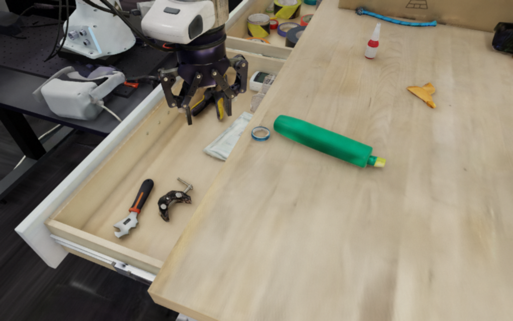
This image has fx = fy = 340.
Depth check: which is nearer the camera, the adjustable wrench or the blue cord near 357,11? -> adjustable wrench
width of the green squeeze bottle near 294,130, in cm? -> 4.4
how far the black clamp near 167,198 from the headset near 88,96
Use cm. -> 33.6
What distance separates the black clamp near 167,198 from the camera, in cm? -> 72.8
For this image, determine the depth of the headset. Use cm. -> 82.6
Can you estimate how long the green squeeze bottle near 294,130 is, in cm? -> 20.2
